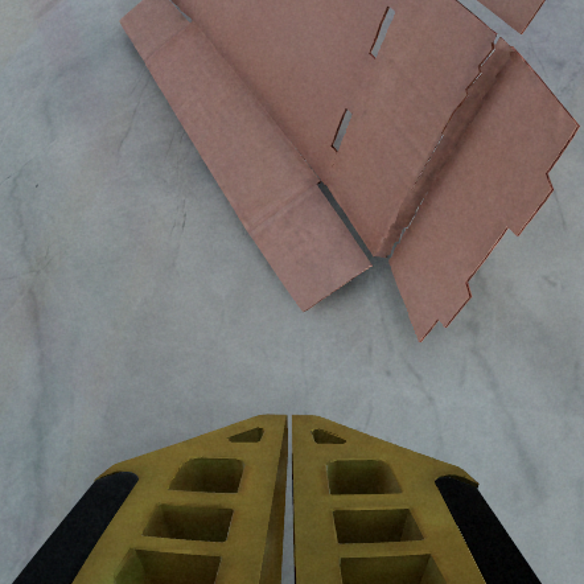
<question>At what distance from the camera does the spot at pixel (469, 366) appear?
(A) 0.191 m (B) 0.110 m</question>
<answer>A</answer>
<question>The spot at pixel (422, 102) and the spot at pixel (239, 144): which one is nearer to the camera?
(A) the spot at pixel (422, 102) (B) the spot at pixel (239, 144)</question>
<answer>A</answer>
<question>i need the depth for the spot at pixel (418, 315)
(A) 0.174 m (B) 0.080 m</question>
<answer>A</answer>
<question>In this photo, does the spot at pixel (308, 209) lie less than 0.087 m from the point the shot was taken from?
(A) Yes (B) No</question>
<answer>B</answer>
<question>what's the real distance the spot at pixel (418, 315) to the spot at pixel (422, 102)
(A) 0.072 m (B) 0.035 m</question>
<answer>A</answer>
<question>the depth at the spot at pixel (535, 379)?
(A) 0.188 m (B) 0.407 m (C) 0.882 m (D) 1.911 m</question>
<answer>A</answer>
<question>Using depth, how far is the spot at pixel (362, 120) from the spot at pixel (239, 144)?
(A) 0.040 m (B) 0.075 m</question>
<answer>B</answer>
